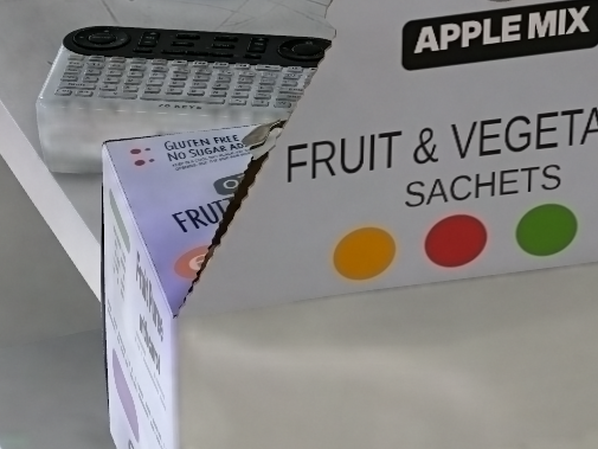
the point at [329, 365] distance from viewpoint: 1.81 m
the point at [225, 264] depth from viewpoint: 1.78 m
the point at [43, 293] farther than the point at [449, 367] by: 0.58 m
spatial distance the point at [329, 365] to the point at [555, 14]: 0.17 m
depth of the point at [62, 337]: 2.42 m
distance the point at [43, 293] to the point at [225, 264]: 0.64 m
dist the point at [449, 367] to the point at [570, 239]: 0.07 m
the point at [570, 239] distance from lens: 1.81 m
